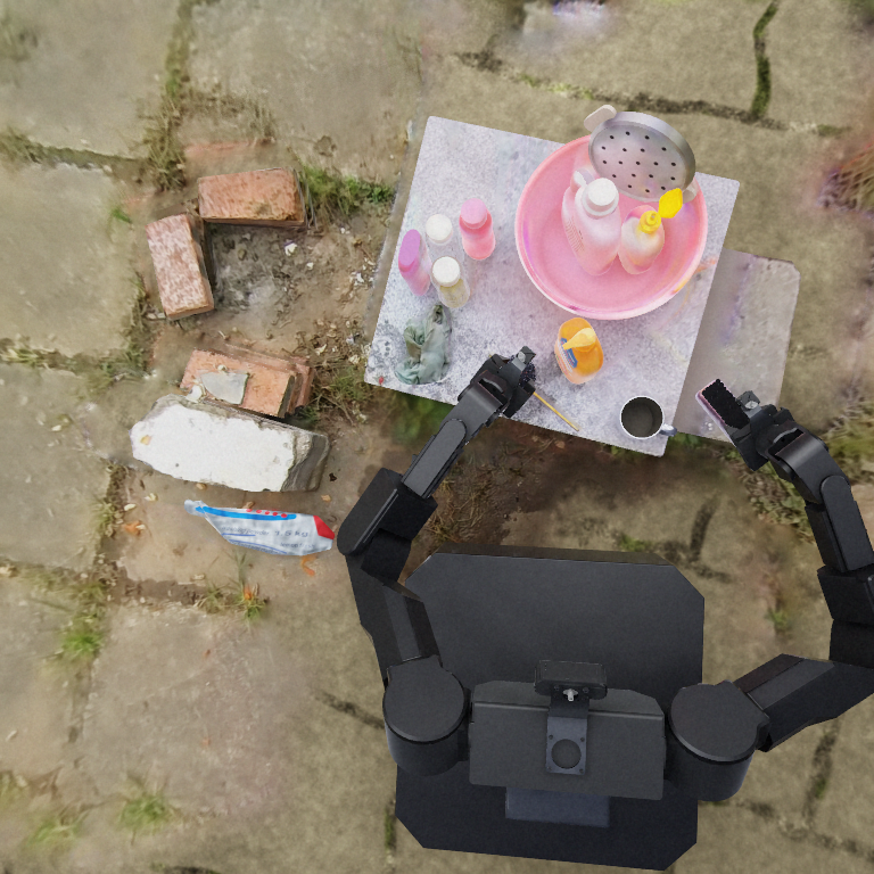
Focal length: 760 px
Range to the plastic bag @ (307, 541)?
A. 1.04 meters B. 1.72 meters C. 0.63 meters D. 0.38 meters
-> B
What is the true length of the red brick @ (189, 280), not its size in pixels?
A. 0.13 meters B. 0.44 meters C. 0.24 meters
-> C
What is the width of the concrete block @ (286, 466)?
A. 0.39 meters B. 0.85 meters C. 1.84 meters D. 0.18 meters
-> D
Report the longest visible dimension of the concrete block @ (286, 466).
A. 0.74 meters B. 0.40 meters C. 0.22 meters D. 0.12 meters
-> B
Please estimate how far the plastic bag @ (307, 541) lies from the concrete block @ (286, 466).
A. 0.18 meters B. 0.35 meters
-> A
